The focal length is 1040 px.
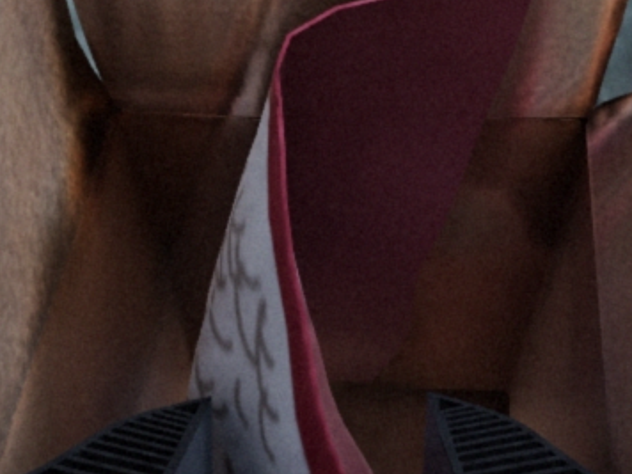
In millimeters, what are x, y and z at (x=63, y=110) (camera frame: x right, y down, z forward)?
(-47, -23, 194)

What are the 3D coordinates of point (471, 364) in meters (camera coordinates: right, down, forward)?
(0.045, 0.037, 0.304)

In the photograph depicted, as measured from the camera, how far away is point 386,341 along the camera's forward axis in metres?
0.262

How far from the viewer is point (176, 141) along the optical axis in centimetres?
22.1

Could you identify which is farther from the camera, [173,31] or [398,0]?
[173,31]

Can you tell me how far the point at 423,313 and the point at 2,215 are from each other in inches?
5.33

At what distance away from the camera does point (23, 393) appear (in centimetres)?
18.1

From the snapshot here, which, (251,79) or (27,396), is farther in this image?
(251,79)

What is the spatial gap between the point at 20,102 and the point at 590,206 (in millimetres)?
109

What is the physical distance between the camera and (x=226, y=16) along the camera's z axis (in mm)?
194

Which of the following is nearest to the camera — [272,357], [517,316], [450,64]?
[272,357]

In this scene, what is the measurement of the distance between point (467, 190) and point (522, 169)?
0.044 feet

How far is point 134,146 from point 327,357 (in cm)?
8.7

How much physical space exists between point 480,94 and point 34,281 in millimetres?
88

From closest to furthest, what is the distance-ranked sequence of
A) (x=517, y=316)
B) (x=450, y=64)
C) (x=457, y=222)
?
(x=450, y=64)
(x=457, y=222)
(x=517, y=316)

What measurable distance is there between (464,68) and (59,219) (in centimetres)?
7.9

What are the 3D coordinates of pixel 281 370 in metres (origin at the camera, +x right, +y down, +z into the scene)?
(-0.005, 0.021, 0.166)

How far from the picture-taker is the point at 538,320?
0.266m

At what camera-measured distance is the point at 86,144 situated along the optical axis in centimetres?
20.2

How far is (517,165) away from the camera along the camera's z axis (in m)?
0.222

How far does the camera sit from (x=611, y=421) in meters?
0.172

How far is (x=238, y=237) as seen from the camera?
0.180 metres
